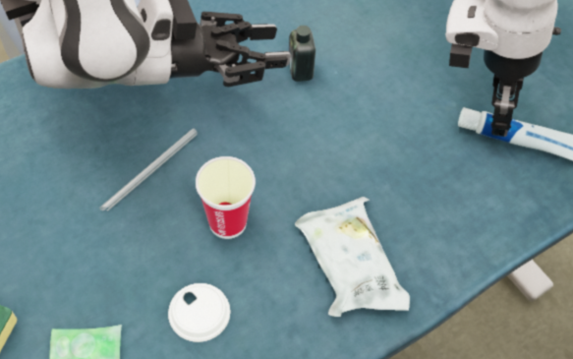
> Report the depth value at the clear plastic strip at [168, 155].
115.0 cm
> Between the black bottle at [306, 55] and the clear plastic strip at [168, 155], how far is it?
25.2 cm
> Estimate depth: the spot at pixel [267, 26].
113.6 cm
> Depth check: which is nearer the camera, the black bottle at [306, 55] or the spot at pixel [12, 324]?
the spot at pixel [12, 324]
> Is the white snack bag at [342, 252] less than 50 cm away from where the picture was taken? (Y/N)
N
> Estimate depth: the spot at pixel [507, 122].
106.8 cm
> distance from the spot at pixel [242, 168] to the white snack bag at [342, 252]?
17.2 cm
> Determine the distance from the spot at pixel [267, 26] to the spot at pixel [231, 195].
24.9 cm
